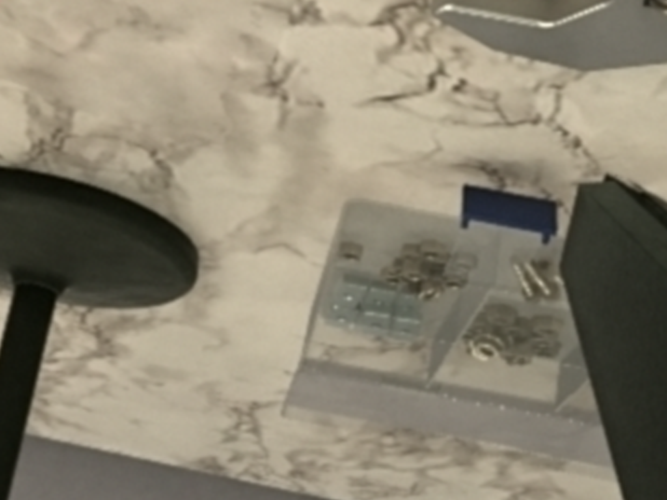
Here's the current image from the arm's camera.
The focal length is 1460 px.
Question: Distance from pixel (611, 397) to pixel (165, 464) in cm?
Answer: approx 80.5 cm

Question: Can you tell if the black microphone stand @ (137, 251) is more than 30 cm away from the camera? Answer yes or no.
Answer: Yes

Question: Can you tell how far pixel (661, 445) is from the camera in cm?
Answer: It's about 11.7 cm away.

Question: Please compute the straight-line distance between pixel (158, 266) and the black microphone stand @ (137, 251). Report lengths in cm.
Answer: roughly 1.4 cm

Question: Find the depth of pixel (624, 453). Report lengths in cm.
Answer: Somewhere near 12.7 cm.

